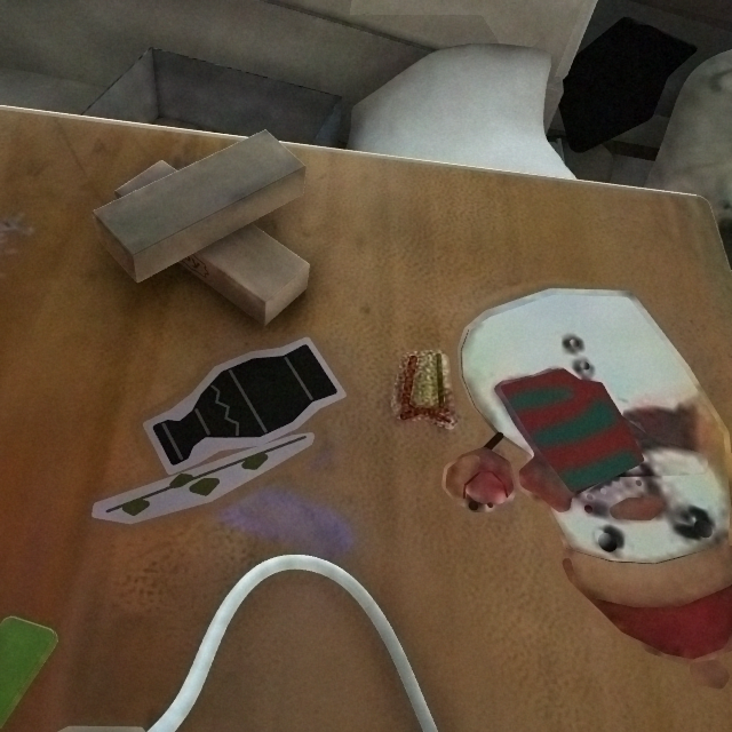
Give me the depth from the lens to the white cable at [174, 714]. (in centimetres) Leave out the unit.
13.1
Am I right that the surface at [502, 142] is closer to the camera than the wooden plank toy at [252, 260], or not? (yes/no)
No
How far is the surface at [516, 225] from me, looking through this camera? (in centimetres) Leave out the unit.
32.0
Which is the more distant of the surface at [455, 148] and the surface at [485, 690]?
surface at [455, 148]
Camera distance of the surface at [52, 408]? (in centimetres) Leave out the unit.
24.4
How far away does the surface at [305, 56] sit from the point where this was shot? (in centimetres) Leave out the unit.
118.4
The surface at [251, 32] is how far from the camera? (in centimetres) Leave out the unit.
119.0
